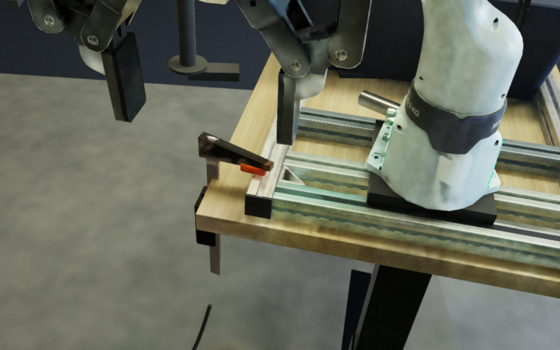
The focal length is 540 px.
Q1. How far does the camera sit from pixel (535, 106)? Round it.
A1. around 103cm

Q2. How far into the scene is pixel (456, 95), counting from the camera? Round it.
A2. around 62cm

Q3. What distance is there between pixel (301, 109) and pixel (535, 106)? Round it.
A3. around 47cm

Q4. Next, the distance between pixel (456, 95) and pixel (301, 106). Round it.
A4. around 34cm

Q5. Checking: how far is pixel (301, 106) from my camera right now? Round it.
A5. around 92cm

